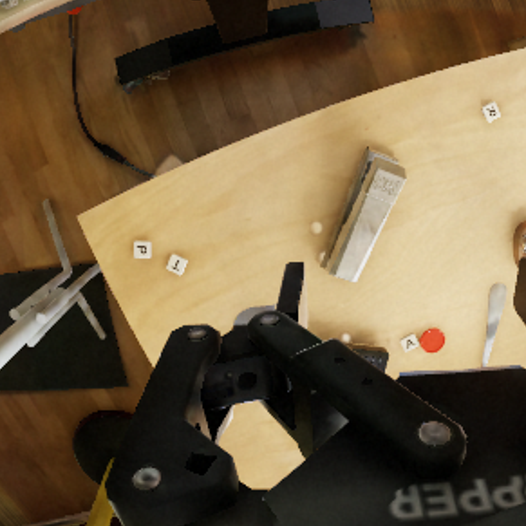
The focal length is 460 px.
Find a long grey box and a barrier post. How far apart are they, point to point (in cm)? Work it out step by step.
Long grey box: at (358, 230), depth ≈ 44.2 cm
Barrier post: at (105, 440), depth ≈ 128.4 cm
Difference across the image ≈ 94.0 cm
Depth difference = 128.4 - 44.2 = 84.2 cm
Distance = sqrt(difference across the image^2 + depth difference^2) = sqrt(94.0^2 + 84.2^2) = 126.2 cm
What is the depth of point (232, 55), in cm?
107.4
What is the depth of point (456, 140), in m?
0.479
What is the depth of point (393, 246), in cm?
50.4
